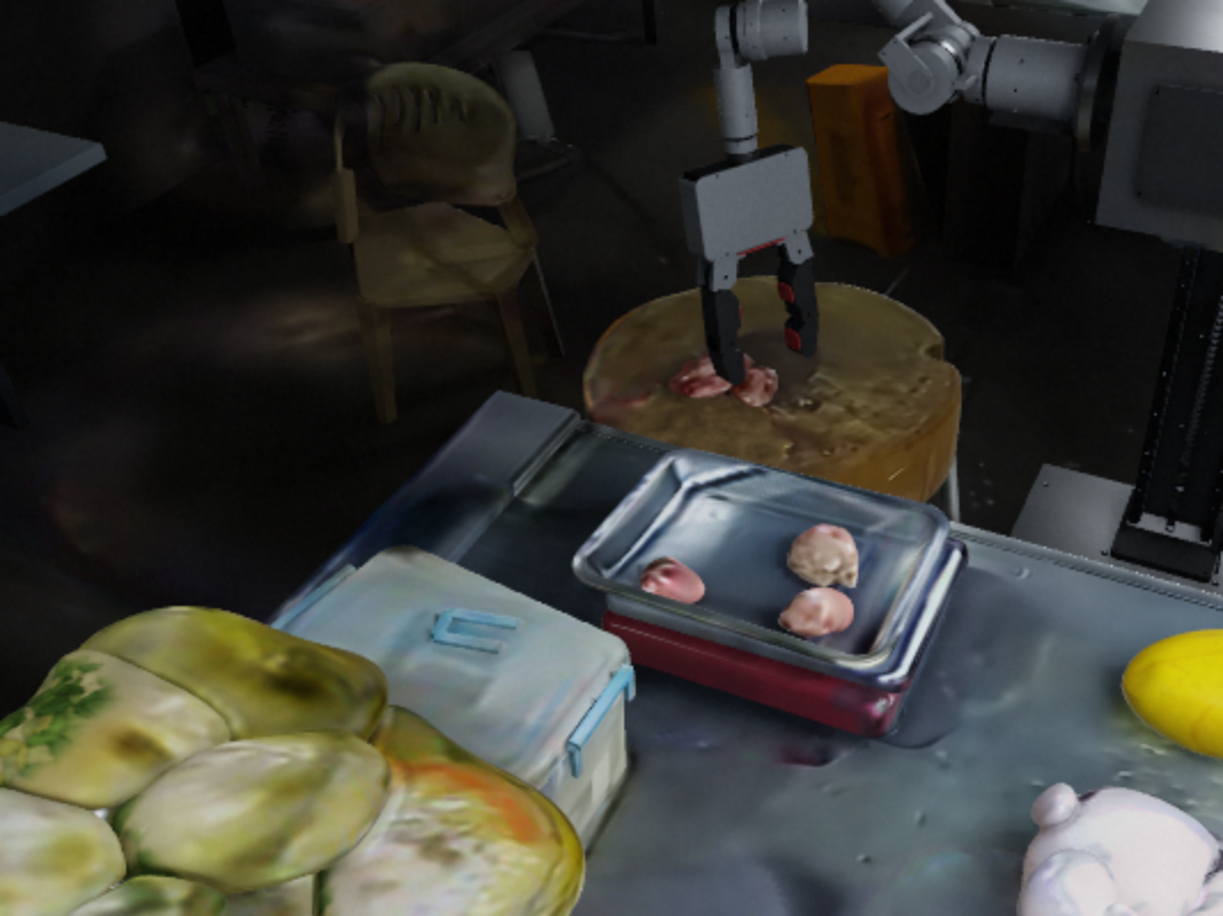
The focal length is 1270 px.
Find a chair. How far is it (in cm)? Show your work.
Position in the image: (398, 260)
Edges: (351, 254), (529, 217)
Apparent size = √((529 - 351)² + (254 - 217)²) = 182 px
Real size ≈ 47.4 cm
Depth = focal length × real size / apparent size = 1270 × 47.4 / 182 = 330.8 cm
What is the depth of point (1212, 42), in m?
1.449
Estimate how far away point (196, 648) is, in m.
1.111
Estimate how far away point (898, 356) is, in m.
2.051
